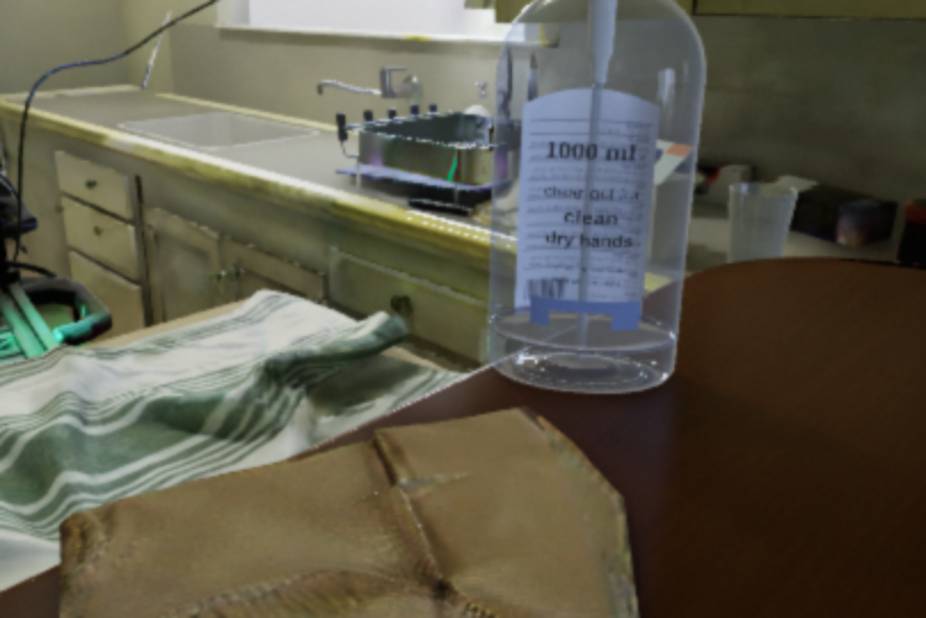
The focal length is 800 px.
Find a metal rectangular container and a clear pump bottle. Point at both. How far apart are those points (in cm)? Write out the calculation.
Metal rectangular container: at (424, 159), depth ~ 143.3 cm
Clear pump bottle: at (632, 53), depth ~ 35.7 cm
Offset across the image ~ 13.3 cm
Depth offset = 143.3 - 35.7 = 107.6 cm
Distance = sqrt(offset across the image**2 + depth offset**2) = sqrt(13.3**2 + 107.6**2) = 108.4 cm
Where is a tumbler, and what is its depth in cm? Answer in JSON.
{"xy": [748, 239], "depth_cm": 102.9}
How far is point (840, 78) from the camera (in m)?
1.326
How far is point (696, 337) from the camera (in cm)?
48.5
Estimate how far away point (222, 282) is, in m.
1.872
